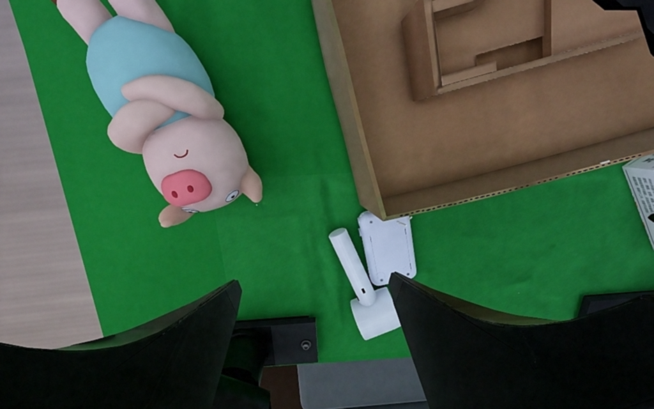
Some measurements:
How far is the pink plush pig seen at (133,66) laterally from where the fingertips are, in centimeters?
left by 13.8
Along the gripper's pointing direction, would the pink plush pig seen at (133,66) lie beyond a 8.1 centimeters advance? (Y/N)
Y
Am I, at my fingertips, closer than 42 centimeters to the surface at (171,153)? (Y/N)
Y
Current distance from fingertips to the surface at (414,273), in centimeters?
24.5
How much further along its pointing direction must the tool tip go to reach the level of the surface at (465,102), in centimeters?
20.9
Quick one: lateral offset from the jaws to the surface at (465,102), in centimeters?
right by 18.0
